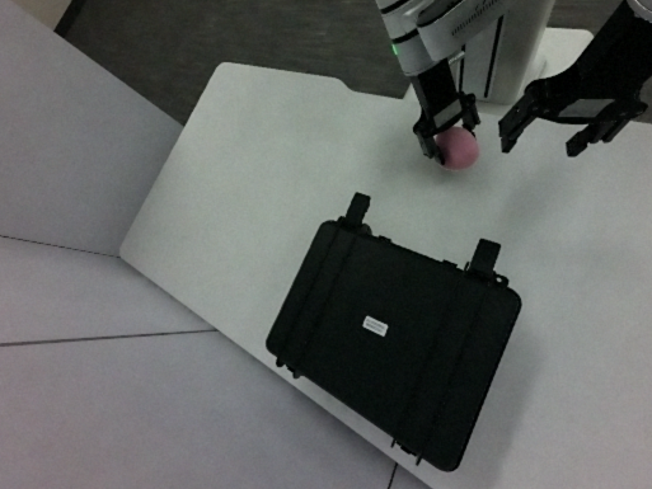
### Looking at this photo, is the black box near (426, 337) or the spot at pixel (486, 155) farther from where the picture was taken?
A: the black box near (426, 337)
B: the spot at pixel (486, 155)
B

### the depth at the pink peach near (455, 141)?
A: 71.5 centimetres
B: 25.9 centimetres
C: 43.0 centimetres
D: 15.5 centimetres
C

### What's the distance between the spot at pixel (589, 235) and the black box near (426, 337)?
A: 41.0 centimetres
B: 29.1 centimetres
B

### In terms of depth, which comes first from the camera: the spot at pixel (385, 186) or the spot at pixel (589, 235)?
A: the spot at pixel (385, 186)
B: the spot at pixel (589, 235)
B

### For this photo, is the spot at pixel (287, 47) or the spot at pixel (359, 225) closer to the camera?
A: the spot at pixel (287, 47)
B: the spot at pixel (359, 225)
B

